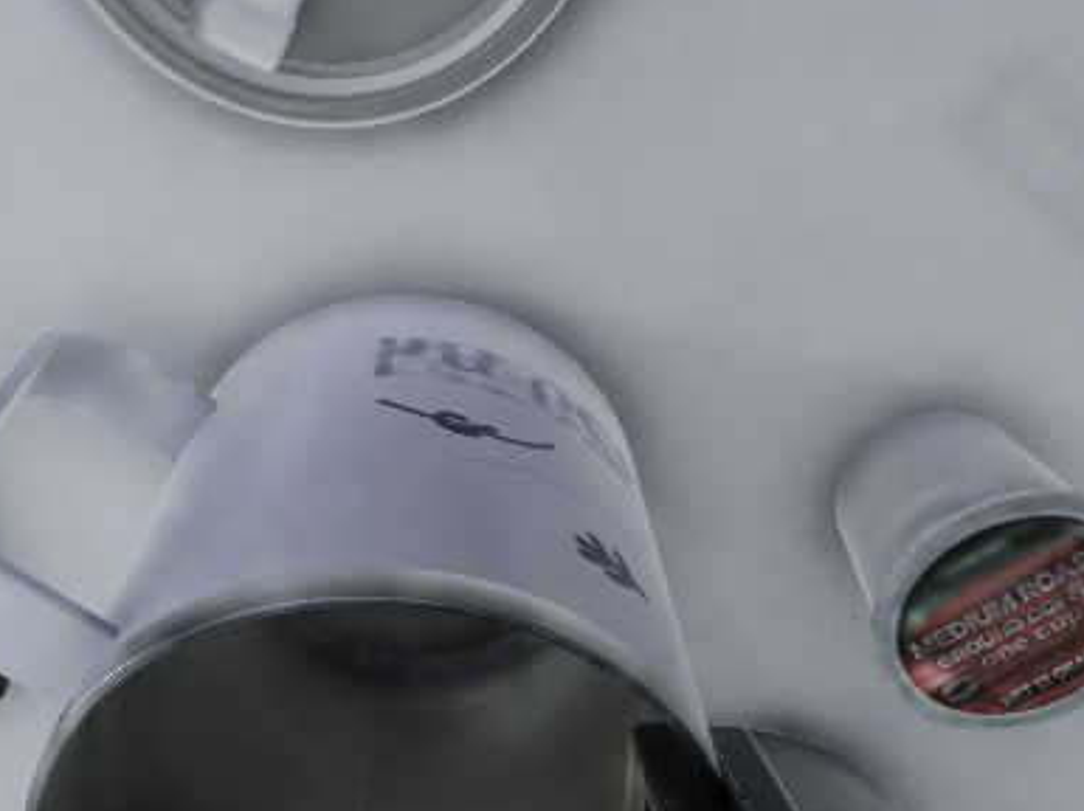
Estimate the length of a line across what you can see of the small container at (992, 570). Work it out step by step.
True size ≈ 4.8 cm
Edges: (904, 709), (1050, 473)
Size in pixels = √((1050 - 904)² + (709 - 473)²) = 278 px
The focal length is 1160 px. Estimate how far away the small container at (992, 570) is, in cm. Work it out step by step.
Depth = focal length × true size / size in pixels = 1160 × 4.8 / 278 = 20.0 cm
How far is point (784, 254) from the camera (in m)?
0.211
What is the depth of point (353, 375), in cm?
17.6
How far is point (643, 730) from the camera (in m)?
0.158
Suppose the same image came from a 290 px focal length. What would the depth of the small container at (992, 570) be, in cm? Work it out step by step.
Depth = focal length × true size / size in pixels = 290 × 4.8 / 278 = 5.0 cm
